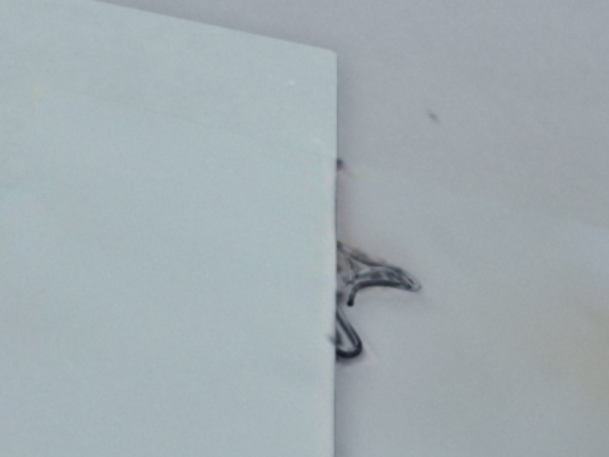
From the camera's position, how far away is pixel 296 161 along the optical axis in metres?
0.369

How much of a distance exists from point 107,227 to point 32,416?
6.8 centimetres

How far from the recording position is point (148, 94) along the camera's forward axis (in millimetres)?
374

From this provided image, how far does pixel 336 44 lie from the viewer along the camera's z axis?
1.413ft

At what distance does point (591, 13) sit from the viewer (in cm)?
49.4

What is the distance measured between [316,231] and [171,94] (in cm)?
7.5

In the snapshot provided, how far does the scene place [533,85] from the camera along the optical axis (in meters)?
0.444

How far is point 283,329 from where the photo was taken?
1.046 ft

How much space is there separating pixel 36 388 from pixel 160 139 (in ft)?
0.341

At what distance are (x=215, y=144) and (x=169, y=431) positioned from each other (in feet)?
0.368

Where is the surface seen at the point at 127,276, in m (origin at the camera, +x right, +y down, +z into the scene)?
(-0.051, 0.014, 0.319)

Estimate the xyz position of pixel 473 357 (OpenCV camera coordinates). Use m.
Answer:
(0.053, 0.040, 0.337)

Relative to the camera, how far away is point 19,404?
284mm

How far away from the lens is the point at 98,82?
14.67 inches

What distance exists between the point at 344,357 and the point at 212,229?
5.8 cm

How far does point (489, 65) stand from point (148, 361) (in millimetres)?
215

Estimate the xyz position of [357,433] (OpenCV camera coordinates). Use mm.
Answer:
(15, 58, 309)

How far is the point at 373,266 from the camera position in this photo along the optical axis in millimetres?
350
